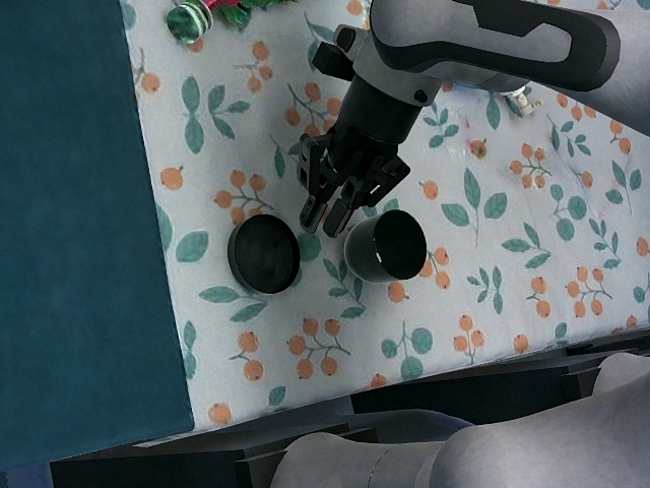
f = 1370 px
Question: Depth of the black round container at (403, 257) from the viewer?
Answer: About 152 centimetres from the camera.

Question: Looking at this photo, what's the depth of the colourful feather toy at (179, 20)?
Answer: The camera is 141 centimetres from the colourful feather toy at (179, 20).

Question: Looking at this photo, what's the depth of the surface at (564, 175)?
Answer: Roughly 176 centimetres.

Question: How far off is the surface at (571, 404) from whoever took this picture?
Answer: Estimated at 111 centimetres.

Question: Is the surface at (500, 287) set back farther from the camera than the surface at (56, 307)?
Answer: Yes

Question: In this picture, how far from the camera is the surface at (243, 260)?
Answer: Its depth is about 142 centimetres.

Question: Report the depth value at the surface at (55, 298).
Answer: Maybe 129 centimetres.

Question: Along the viewing direction, how far away is the surface at (22, 389)?
Answer: Its depth is about 126 centimetres.

